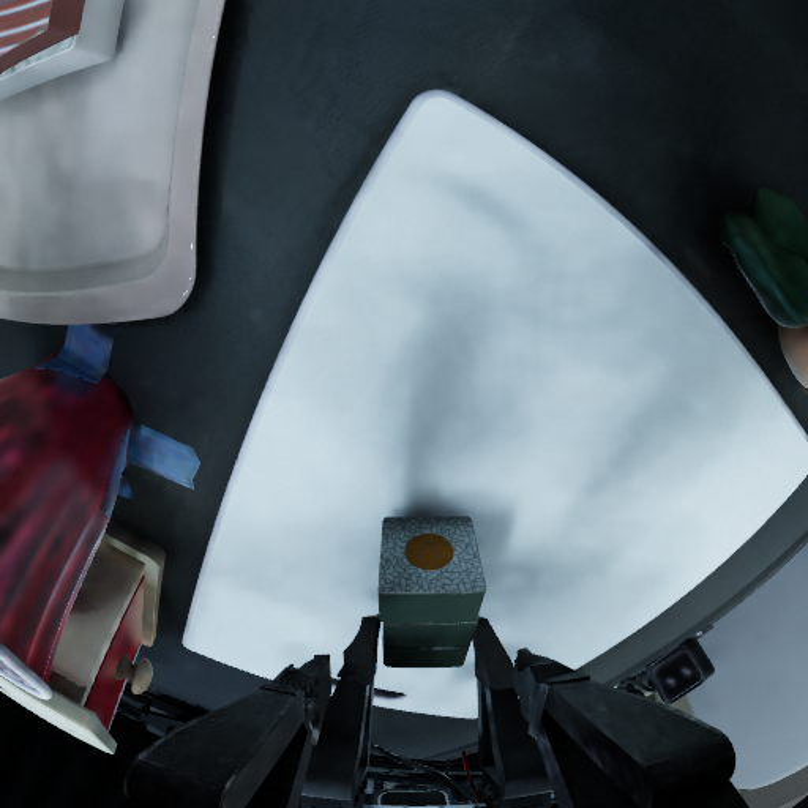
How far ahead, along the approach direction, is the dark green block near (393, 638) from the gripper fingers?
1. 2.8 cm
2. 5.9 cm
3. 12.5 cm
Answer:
1. 2.8 cm
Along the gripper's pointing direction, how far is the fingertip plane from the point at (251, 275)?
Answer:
2.1 cm
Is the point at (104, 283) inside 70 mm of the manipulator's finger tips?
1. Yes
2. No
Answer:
2. No
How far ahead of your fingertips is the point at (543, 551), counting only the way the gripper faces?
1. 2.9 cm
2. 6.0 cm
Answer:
2. 6.0 cm
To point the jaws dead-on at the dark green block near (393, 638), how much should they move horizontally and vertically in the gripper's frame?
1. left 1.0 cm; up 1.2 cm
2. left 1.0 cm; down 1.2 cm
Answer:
2. left 1.0 cm; down 1.2 cm
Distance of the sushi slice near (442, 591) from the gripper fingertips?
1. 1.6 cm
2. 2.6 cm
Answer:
2. 2.6 cm
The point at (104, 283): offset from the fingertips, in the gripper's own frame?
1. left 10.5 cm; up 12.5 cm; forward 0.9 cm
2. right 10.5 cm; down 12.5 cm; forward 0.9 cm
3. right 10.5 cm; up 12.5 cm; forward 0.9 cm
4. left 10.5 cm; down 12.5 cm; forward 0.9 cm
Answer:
1. left 10.5 cm; up 12.5 cm; forward 0.9 cm
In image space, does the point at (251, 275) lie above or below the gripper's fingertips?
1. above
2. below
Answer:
1. above
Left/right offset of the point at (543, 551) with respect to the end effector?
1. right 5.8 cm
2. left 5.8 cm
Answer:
1. right 5.8 cm
